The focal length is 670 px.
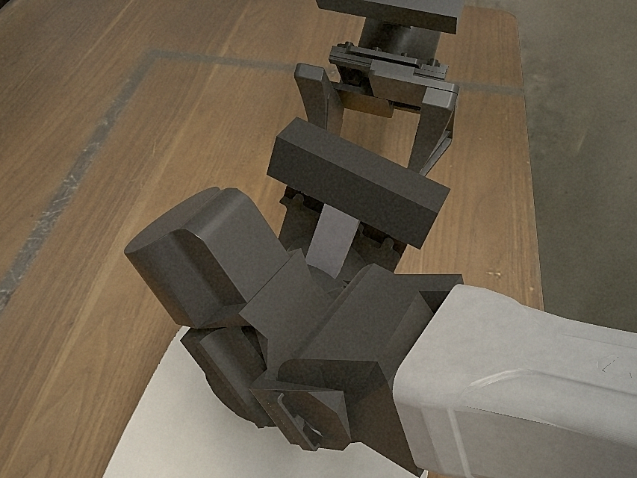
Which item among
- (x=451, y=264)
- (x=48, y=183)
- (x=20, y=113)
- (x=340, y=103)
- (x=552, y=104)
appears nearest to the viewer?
(x=340, y=103)

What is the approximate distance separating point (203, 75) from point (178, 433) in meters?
0.51

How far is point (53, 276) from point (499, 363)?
0.47 meters

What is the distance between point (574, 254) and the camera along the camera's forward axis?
1.31 metres

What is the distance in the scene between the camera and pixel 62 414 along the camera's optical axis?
50.6cm

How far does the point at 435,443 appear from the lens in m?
0.26

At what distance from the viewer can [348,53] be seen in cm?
45.9

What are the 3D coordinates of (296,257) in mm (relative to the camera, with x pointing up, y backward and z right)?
(-9, -325, -11)

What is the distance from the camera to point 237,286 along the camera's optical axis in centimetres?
30.1

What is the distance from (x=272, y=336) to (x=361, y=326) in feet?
0.15

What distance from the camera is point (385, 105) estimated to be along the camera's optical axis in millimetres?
513

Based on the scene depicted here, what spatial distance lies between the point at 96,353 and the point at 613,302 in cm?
114.4

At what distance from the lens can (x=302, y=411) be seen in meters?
0.29

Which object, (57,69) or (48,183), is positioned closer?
(48,183)

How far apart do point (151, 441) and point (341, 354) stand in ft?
0.86

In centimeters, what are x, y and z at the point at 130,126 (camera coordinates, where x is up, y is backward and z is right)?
(13.0, -76.8, -21.7)

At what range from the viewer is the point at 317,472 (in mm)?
475

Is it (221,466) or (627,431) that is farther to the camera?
(221,466)

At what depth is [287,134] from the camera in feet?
1.13

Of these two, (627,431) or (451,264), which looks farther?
(451,264)

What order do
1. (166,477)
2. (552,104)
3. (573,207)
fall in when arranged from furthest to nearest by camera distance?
(573,207) > (552,104) > (166,477)

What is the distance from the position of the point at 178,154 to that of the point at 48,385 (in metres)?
0.30

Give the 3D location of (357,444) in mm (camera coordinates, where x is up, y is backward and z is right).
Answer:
(-150, -489, 28)
